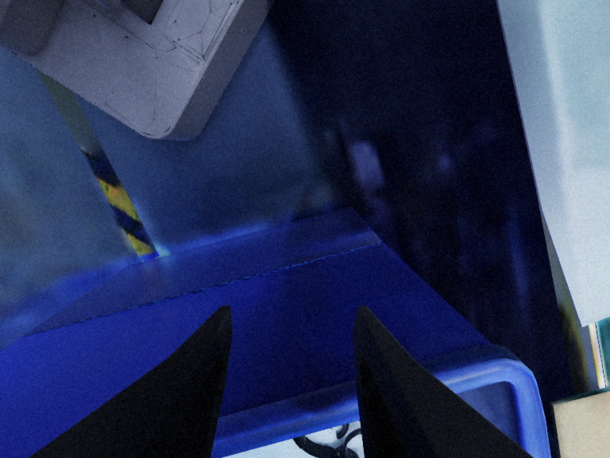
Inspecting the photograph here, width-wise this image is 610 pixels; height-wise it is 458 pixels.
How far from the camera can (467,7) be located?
0.862 metres

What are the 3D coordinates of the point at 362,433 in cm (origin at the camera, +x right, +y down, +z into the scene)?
(1.7, 5.9, 9.9)

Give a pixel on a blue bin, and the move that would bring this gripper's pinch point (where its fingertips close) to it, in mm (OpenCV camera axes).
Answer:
[324, 237], offset (46, -13, 610)

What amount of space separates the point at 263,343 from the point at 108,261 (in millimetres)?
824

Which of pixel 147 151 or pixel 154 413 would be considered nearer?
pixel 154 413

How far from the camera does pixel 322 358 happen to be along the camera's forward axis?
1.042 feet

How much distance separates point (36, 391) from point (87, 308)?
0.983 ft

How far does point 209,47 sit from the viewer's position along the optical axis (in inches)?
25.76

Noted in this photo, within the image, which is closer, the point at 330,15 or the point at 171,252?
the point at 330,15

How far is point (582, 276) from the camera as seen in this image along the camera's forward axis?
0.736 ft

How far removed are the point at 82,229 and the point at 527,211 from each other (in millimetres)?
1286

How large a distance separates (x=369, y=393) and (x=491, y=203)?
3.367 ft

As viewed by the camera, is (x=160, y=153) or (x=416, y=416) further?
(x=160, y=153)

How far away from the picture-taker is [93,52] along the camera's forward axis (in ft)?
2.142

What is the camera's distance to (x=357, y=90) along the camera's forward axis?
905 mm

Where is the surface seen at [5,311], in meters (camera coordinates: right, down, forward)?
(-0.912, 0.251, 1.040)

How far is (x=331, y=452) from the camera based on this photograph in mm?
663

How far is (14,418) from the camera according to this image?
364 mm
